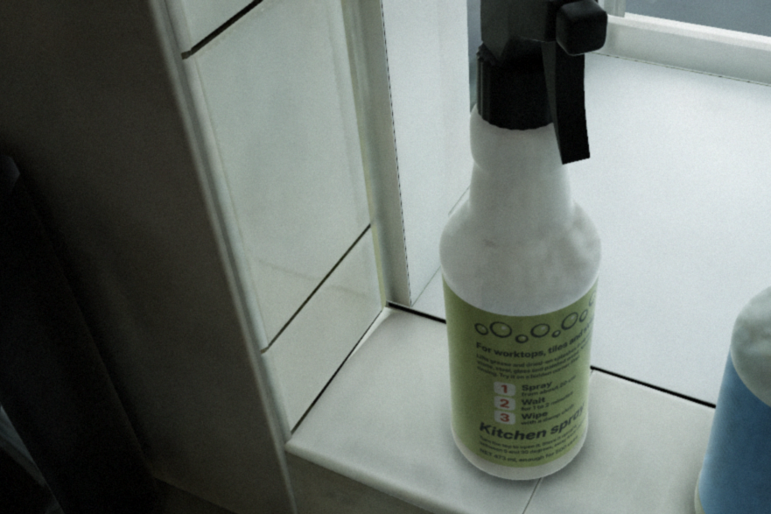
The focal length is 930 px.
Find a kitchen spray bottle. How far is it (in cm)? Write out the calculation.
Location: (505, 357)
Endpoints: (442, 287), (595, 300)
Apparent size = √((595 - 442)² + (300 - 287)²) = 154 px
True size ≈ 6.2 cm
Depth = focal length · true size / apparent size = 930 · 6.2 / 154 = 37.4 cm
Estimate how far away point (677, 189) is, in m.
0.595
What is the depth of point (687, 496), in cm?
43.4
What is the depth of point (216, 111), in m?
0.348
